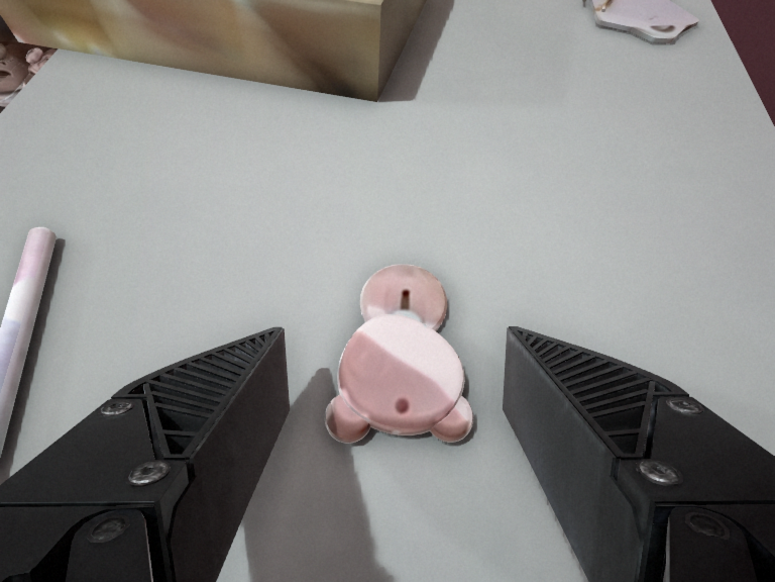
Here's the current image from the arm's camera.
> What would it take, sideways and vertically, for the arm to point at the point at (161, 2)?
left: 4.4 inches and up: 5.4 inches
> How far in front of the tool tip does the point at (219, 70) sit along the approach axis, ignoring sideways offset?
5.1 inches
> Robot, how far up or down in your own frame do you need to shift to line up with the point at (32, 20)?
up: 5.5 inches
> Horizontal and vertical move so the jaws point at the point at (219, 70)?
left: 3.6 inches and up: 4.4 inches
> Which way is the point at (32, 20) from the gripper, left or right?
left
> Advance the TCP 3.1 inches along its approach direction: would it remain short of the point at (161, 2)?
yes
